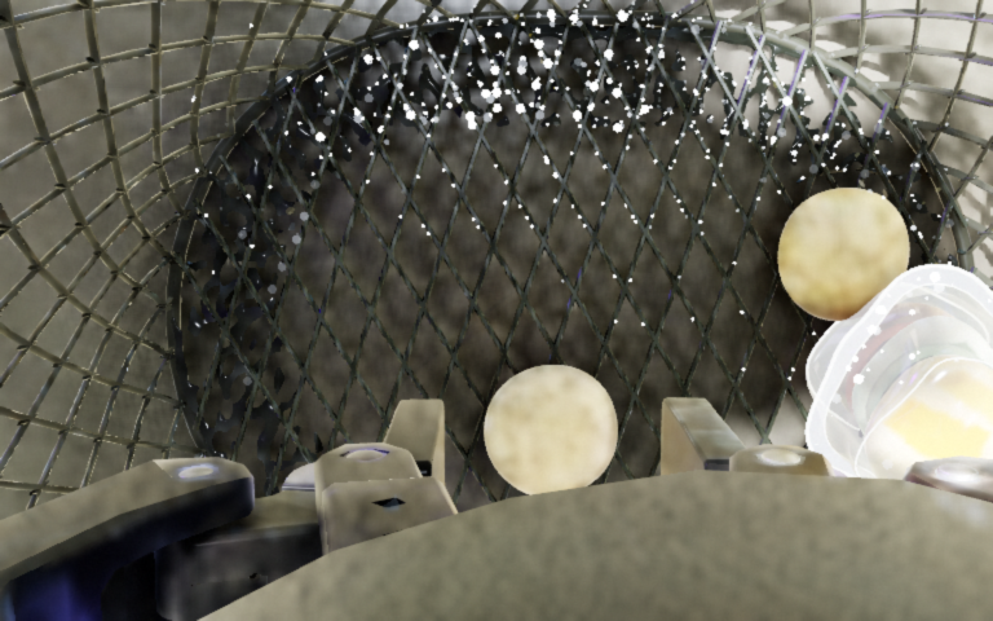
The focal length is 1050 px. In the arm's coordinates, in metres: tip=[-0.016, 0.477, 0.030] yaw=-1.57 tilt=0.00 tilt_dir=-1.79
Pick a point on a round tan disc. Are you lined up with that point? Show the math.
Round tan disc: pixel (577, 424)
Spot straight below the gripper: (547, 440)
Error right in the picture: about 0.005 m
Error up in the picture: about 0.002 m
Picture right, in the arm's axes = (cos(yaw), sin(yaw)) = (cos(-1.57), sin(-1.57)) = (0.001, -1.000)
Picture up, in the arm's axes = (-sin(yaw), cos(yaw)) = (1.000, 0.001)
Move = error right * picture right + error up * picture up = 0.005 * (0.001, -1.000) + 0.002 * (1.000, 0.001) = (0.002, -0.005) m
Target = tip + move = (-0.016, 0.477) + (0.002, -0.005) = (-0.014, 0.472) m
Distance to move = sqrt(0.002^2 + (-0.005)^2) = 0.005 m
Lined up (within 0.02 m)? 0.005 < 0.02, so yes
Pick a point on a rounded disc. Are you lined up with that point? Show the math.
Rounded disc: pixel (851, 263)
Spot straight below the gripper: (547, 440)
Error right in the picture: about 0.052 m
Error up in the picture: about 0.030 m
Picture right, in the arm's axes = (cos(yaw), sin(yaw)) = (cos(-1.57), sin(-1.57)) = (0.001, -1.000)
Picture up, in the arm's axes = (-sin(yaw), cos(yaw)) = (1.000, 0.001)
Move = error right * picture right + error up * picture up = 0.052 * (0.001, -1.000) + 0.030 * (1.000, 0.001) = (0.030, -0.052) m
Target = tip + move = (-0.016, 0.477) + (0.030, -0.052) = (0.014, 0.425) m
Distance to move = sqrt(0.030^2 + (-0.052)^2) = 0.060 m
Lined up (within 0.02 m)? 0.060 >= 0.02, so no
